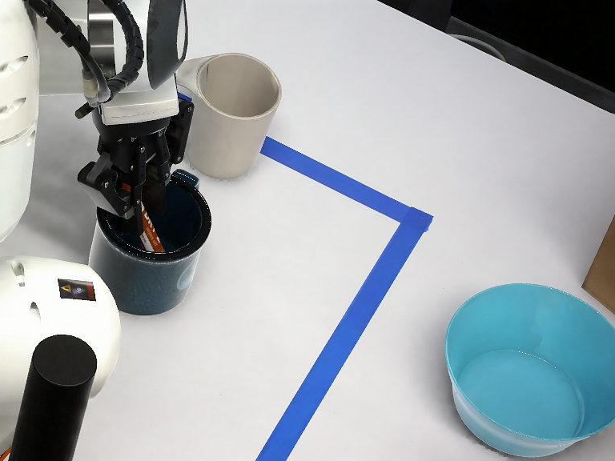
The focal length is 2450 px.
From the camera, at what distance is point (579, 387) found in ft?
7.456

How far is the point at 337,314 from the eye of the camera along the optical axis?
2.278 metres

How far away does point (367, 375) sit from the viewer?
88.22 inches

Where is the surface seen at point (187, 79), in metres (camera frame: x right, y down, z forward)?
(-0.112, -0.141, 2.288)

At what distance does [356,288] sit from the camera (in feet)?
7.552

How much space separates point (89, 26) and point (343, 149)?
555 mm

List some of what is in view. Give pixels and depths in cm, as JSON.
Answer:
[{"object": "mug", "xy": [243, 92], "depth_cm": 235.0}, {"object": "blue bowl", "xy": [522, 351], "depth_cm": 229.2}]

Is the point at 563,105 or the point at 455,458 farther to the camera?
the point at 563,105

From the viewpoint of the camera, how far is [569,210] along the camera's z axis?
241.9 centimetres

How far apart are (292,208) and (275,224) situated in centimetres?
2.8

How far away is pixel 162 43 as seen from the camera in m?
1.909

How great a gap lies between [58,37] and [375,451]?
0.521 meters

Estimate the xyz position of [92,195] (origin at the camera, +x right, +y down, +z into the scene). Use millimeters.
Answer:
(-187, -30, 2121)

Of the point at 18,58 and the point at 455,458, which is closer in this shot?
the point at 18,58

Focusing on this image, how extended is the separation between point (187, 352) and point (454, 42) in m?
0.511

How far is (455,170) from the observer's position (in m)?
2.420

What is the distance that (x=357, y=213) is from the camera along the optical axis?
2.360 meters

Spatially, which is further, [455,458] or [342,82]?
[342,82]
